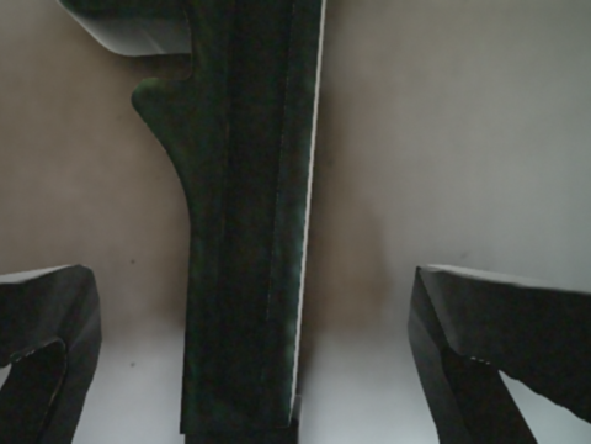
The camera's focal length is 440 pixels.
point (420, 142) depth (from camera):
4.0 inches.
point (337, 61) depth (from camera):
4.1 inches.
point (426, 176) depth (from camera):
4.0 inches.
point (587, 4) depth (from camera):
4.0 inches.
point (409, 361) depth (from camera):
3.9 inches.
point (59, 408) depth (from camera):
2.4 inches.
